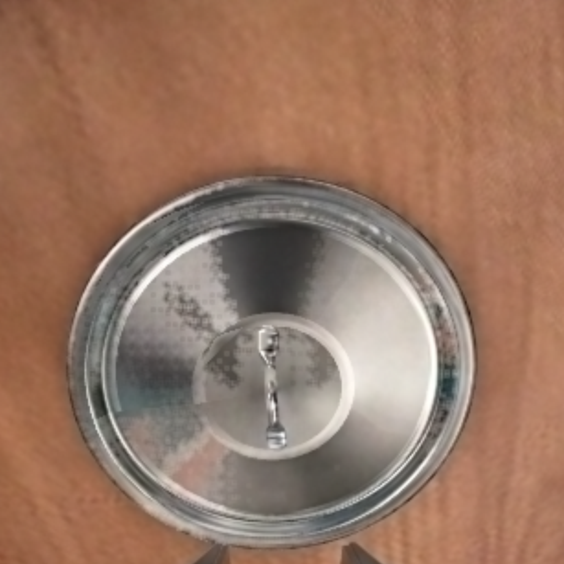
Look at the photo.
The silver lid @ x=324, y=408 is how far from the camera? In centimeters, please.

15.7 cm

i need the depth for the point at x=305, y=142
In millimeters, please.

144 mm

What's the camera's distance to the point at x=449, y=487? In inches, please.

6.7 in

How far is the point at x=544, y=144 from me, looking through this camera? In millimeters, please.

146 mm

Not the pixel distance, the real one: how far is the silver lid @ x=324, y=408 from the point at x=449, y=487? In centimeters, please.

4.5 cm

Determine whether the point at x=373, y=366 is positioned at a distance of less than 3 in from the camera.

no

